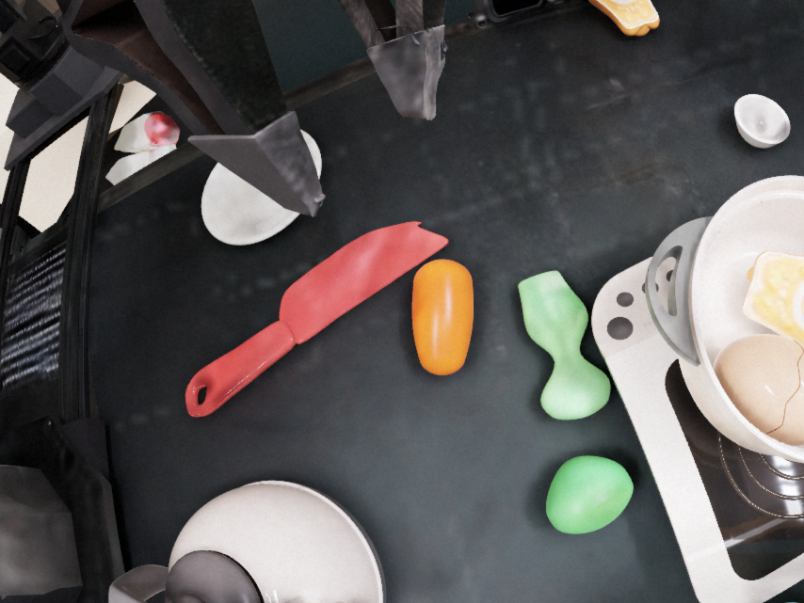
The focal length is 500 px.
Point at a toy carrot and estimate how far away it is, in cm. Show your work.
Pixel: (451, 309)
Opposite edges: (442, 259), (442, 375)
Size in the image = 375 - 259 = 116 px
Actual size ≈ 5.9 cm
Distance = focal length × actual size / size in the image = 500 × 5.9 / 116 = 25.4 cm
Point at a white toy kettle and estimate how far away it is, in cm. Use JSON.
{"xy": [252, 527], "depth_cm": 20.8}
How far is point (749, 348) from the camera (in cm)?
16.2
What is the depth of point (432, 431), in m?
0.260
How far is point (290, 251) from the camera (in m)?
0.324
